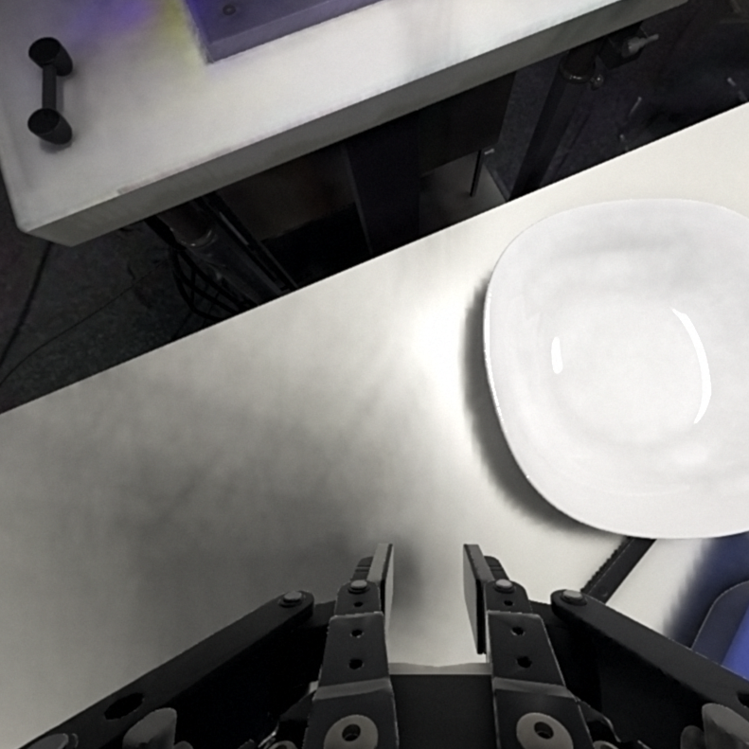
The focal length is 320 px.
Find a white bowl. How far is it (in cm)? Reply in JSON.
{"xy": [672, 380], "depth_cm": 22.4}
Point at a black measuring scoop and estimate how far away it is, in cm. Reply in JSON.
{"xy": [48, 52], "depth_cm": 24.3}
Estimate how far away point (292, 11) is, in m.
0.243
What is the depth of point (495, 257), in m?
0.245
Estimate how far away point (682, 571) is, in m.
0.207
